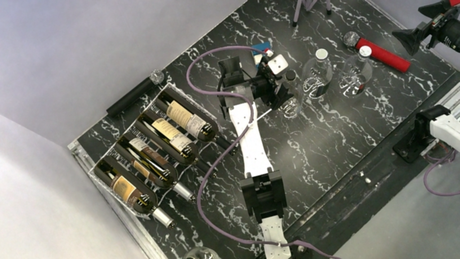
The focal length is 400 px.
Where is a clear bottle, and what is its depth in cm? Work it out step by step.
Pixel: (313, 89)
Endpoints: (301, 76), (330, 80)
Size in the image = √((330 − 301)² + (80 − 76)²) = 29 px
Actual size ≈ 8.8 cm
Distance = focal length × actual size / size in the image = 400 × 8.8 / 29 = 121.4 cm
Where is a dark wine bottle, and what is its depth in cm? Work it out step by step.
Pixel: (117, 176)
Endpoints: (98, 161), (174, 227)
Size in the image = √((174 − 98)² + (227 − 161)²) = 101 px
Actual size ≈ 29.6 cm
Distance = focal length × actual size / size in the image = 400 × 29.6 / 101 = 117.2 cm
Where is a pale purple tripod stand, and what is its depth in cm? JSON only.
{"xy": [308, 6], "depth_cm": 142.5}
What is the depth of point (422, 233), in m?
1.184
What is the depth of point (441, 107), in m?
1.148
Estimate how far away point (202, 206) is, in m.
1.277
